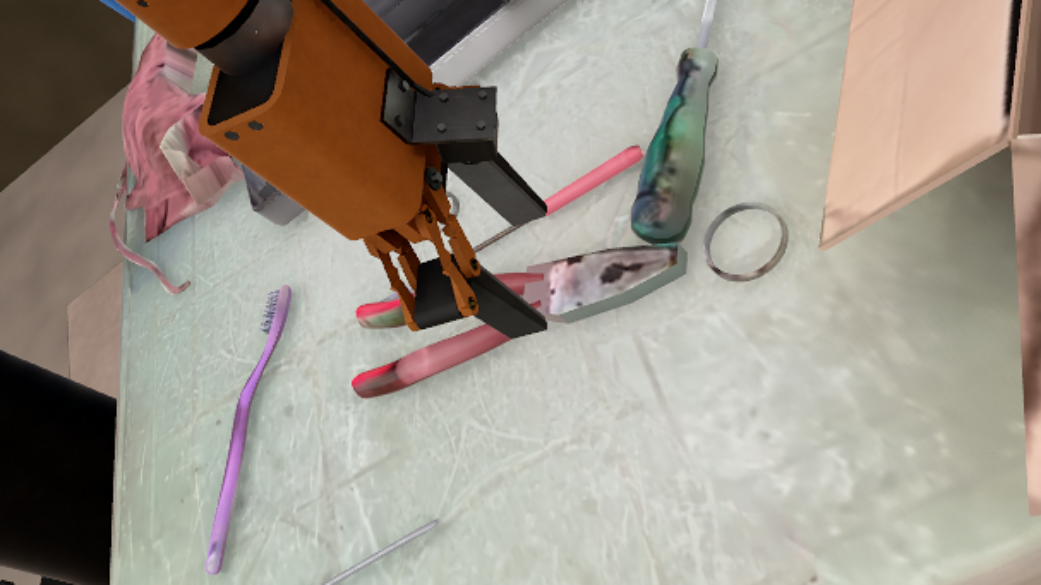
1. How far off is the pinkish red cloth located at (165, 186) from the purple toothbrush located at (228, 479), in cm? Number only.
28.9
